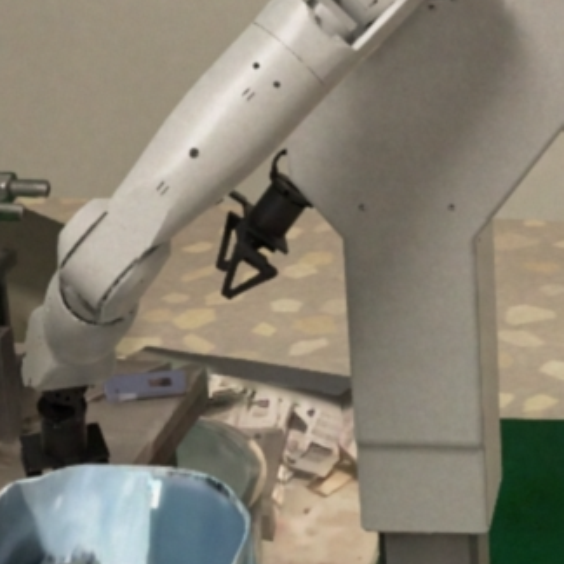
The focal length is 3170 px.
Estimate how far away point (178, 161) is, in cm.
340.3
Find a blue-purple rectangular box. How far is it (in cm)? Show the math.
Location: (164, 378)
Edge pixels: (103, 389), (185, 382)
Apparent size = sqrt((185 - 103)**2 + (389 - 382)**2) = 82 px
Real size ~ 11.4 cm
Distance from the camera = focal length * real size / apparent size = 3170 * 11.4 / 82 = 440.7 cm
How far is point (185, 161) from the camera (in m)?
3.401
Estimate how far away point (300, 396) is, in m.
5.781
